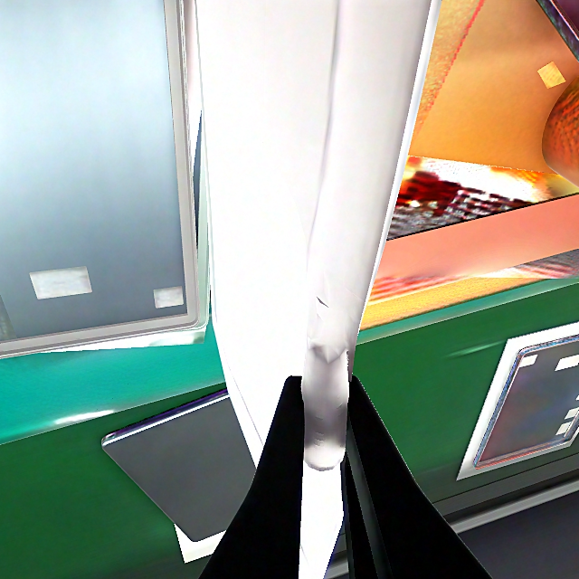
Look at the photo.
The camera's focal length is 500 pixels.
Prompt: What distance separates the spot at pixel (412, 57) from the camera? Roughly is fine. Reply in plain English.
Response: About 3 inches from the camera.

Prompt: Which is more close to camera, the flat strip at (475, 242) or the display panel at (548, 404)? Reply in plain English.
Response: The flat strip is closer.

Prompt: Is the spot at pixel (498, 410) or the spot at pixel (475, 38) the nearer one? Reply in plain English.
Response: I'd say the spot at pixel (475, 38).

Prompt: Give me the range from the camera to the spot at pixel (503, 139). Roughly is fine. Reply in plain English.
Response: It's 14 inches away.

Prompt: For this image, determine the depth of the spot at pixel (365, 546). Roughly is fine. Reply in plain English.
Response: 4 inches, roughly.

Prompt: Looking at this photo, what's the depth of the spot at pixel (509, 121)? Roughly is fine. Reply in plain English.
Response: 14 inches or so.

